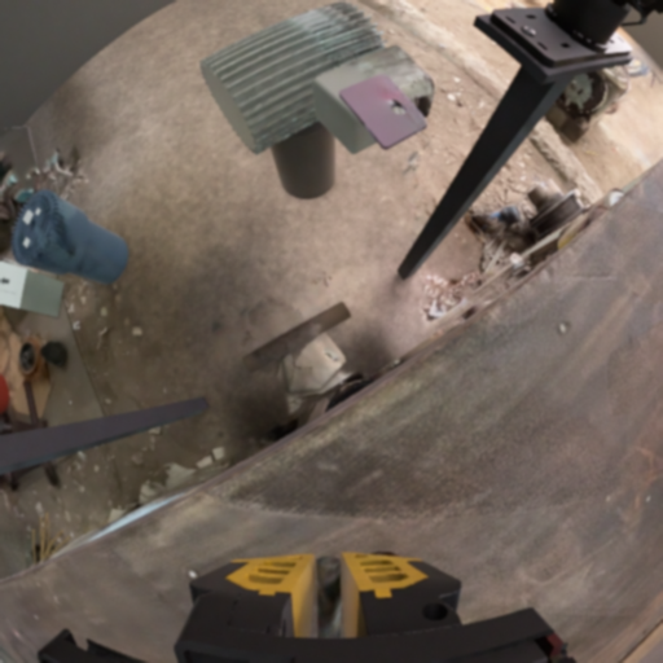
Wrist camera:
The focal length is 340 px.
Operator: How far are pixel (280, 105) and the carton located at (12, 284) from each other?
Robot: 121.1 cm
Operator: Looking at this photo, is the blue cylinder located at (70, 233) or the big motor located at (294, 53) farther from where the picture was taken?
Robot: the blue cylinder
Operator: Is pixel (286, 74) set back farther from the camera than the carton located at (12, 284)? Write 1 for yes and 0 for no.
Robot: 0
